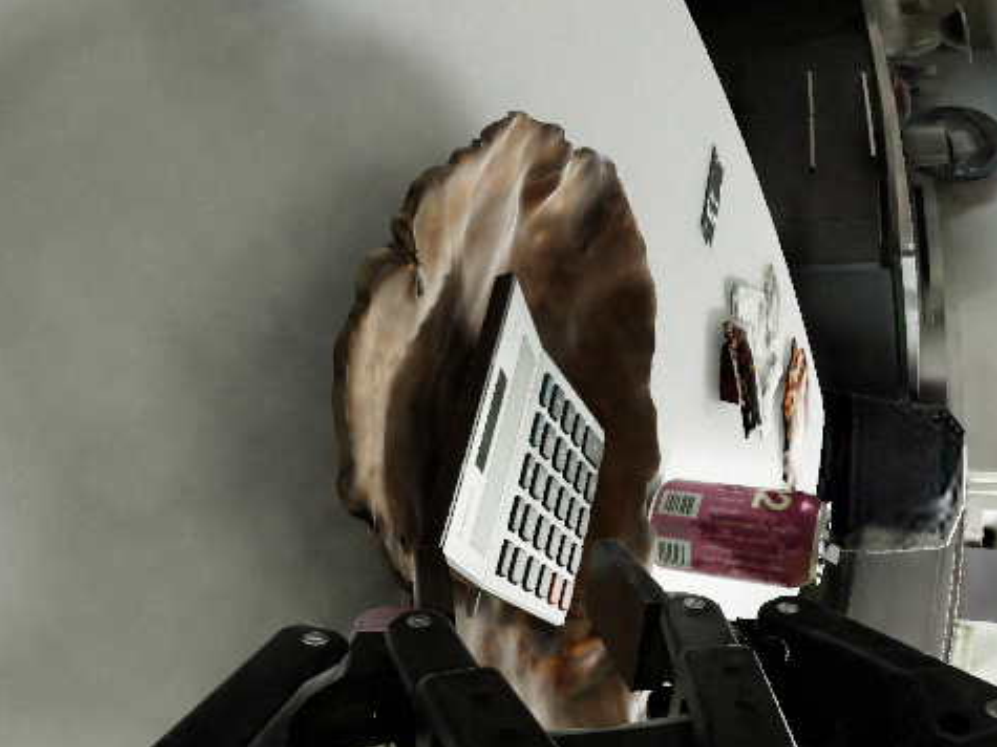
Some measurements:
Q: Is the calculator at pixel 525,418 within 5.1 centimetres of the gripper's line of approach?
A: Yep.
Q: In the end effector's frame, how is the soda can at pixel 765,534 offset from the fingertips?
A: It's 20.3 centimetres to the right, 8.4 centimetres down and 20.5 centimetres forward.
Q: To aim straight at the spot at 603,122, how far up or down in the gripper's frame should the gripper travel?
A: 16.9 centimetres up in the wrist view.
